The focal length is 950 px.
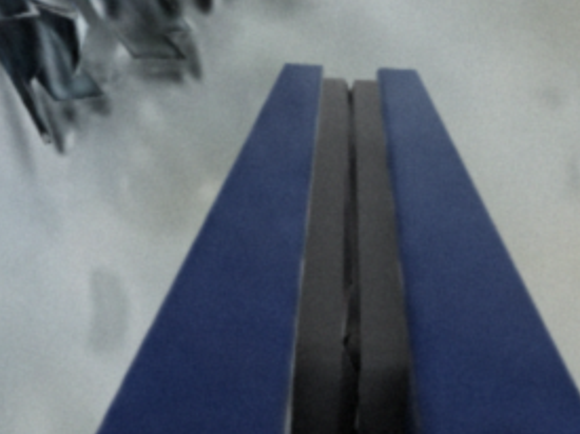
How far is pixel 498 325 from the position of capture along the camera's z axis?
0.040 m

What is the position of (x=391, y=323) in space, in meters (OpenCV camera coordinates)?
(0.004, 0.005, 0.042)

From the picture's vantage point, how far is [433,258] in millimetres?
47

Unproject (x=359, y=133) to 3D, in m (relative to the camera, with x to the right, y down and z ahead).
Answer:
(0.005, -0.006, 0.069)

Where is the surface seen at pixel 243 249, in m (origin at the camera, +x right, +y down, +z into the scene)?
(-0.002, 0.002, 0.047)

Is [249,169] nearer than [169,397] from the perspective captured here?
No

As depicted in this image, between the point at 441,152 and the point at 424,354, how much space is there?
0.089 ft

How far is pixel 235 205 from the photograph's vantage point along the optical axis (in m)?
0.052

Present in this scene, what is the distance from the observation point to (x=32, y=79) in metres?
0.149

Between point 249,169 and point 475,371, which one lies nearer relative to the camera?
point 475,371

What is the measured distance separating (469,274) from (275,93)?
0.113ft

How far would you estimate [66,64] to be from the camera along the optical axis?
14.6 cm

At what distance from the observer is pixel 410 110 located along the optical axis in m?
0.072

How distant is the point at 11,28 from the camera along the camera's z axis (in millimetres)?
150

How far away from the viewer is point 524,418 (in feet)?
0.111

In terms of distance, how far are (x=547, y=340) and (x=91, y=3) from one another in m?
0.124

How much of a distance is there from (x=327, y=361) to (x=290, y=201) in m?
0.016

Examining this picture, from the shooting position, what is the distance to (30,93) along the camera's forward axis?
0.147 meters

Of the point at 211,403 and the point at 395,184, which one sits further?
the point at 395,184
